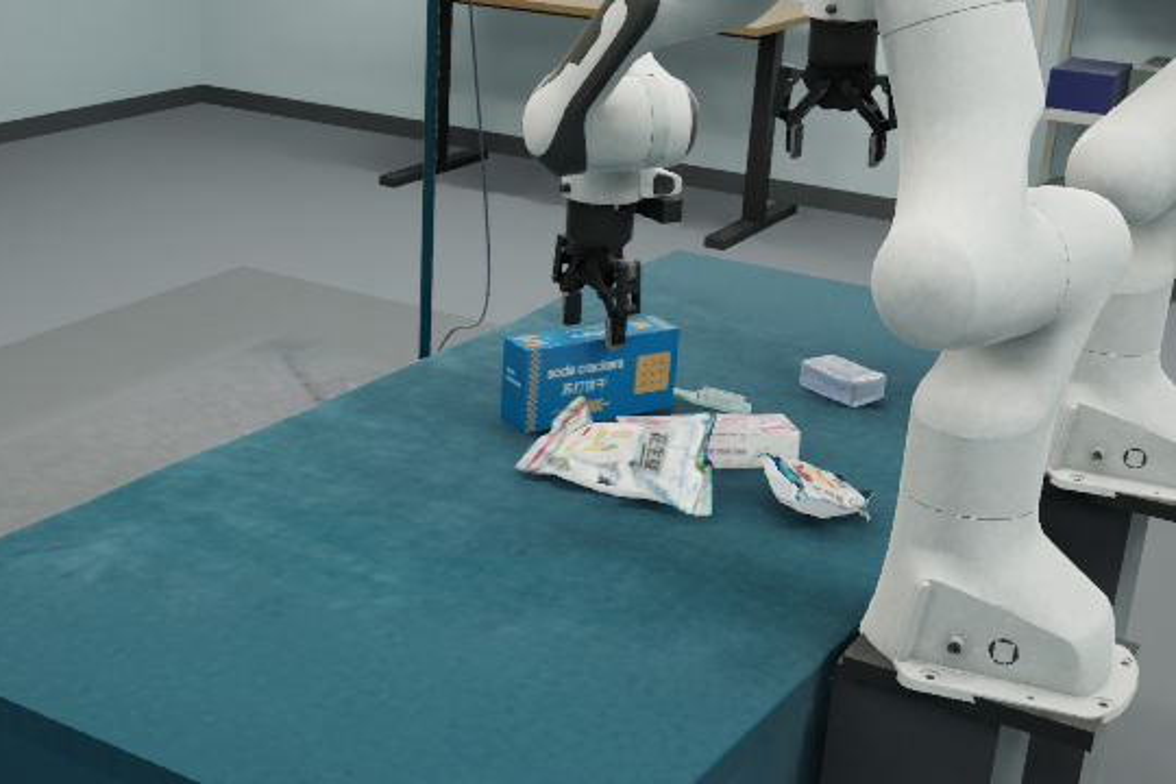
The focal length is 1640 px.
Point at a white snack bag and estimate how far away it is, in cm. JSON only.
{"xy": [610, 467], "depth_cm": 166.4}
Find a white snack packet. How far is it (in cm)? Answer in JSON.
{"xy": [828, 497], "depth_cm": 160.9}
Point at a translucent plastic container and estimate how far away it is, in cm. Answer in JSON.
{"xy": [826, 380], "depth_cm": 197.0}
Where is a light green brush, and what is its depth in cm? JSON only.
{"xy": [721, 401], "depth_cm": 192.5}
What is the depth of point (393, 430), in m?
1.827
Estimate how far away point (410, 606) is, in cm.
144.1
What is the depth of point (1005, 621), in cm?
130.3
